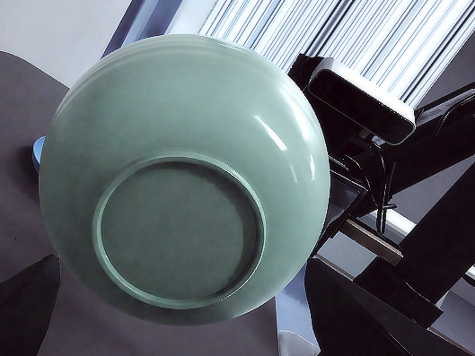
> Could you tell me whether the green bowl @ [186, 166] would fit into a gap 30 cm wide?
yes
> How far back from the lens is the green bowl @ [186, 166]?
13.7 cm
